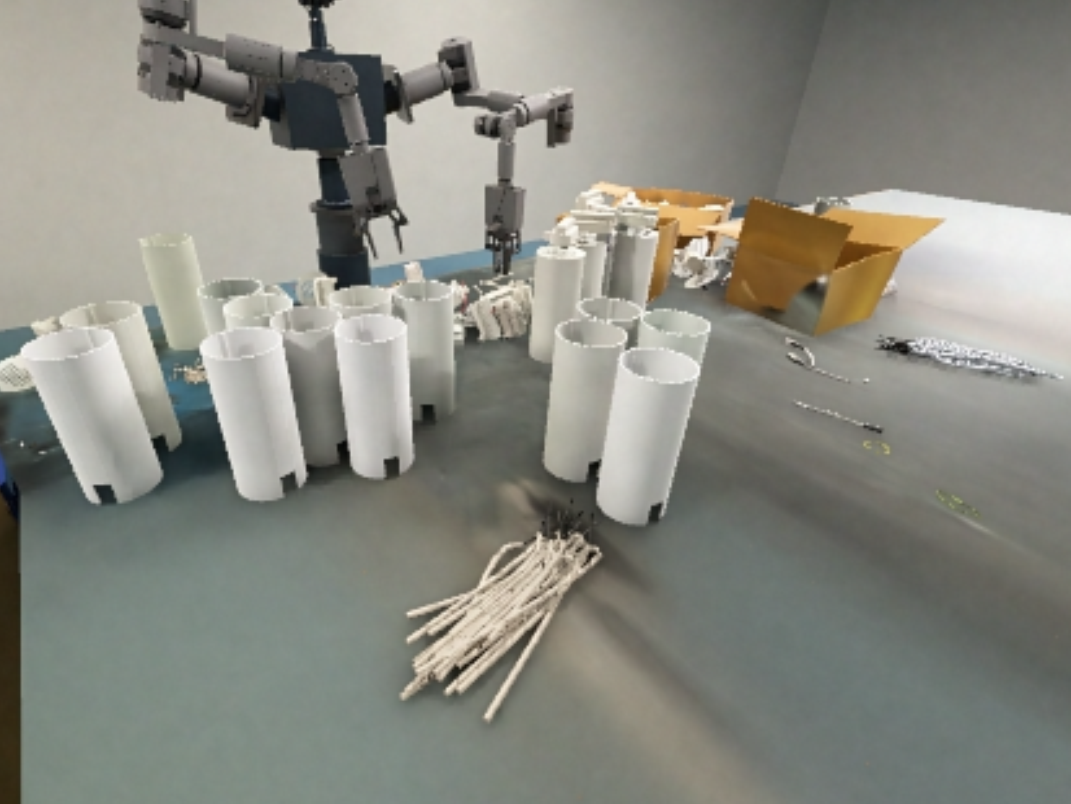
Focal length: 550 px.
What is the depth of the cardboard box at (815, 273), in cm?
106.9
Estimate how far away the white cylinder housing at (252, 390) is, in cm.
65.5
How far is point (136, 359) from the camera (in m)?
0.676
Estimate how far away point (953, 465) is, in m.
0.772
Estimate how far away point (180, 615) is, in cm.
52.8
